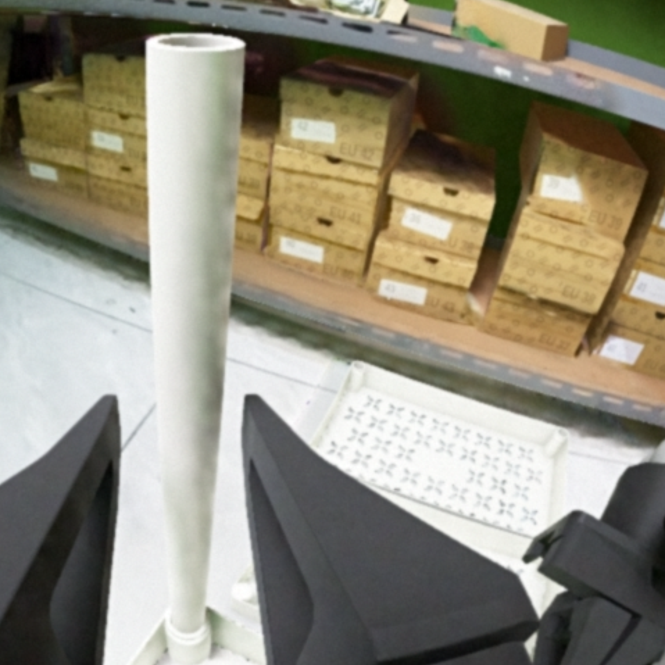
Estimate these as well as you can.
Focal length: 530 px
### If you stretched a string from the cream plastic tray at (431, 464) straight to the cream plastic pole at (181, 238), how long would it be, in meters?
The Euclidean distance from the cream plastic tray at (431, 464) to the cream plastic pole at (181, 238) measures 0.682 metres.

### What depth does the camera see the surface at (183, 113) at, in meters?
The depth of the surface at (183, 113) is 0.067 metres.

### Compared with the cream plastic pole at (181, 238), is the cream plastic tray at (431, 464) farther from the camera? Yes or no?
Yes.

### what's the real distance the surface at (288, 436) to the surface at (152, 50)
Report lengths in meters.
In the real scene, the surface at (288, 436) and the surface at (152, 50) are separated by 0.067 metres, point to point.

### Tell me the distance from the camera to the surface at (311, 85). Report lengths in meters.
The surface at (311, 85) sits 0.641 metres from the camera.

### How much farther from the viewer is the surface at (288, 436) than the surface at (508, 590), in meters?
Along the depth axis, the surface at (288, 436) lies beyond the surface at (508, 590) by 0.041 metres.

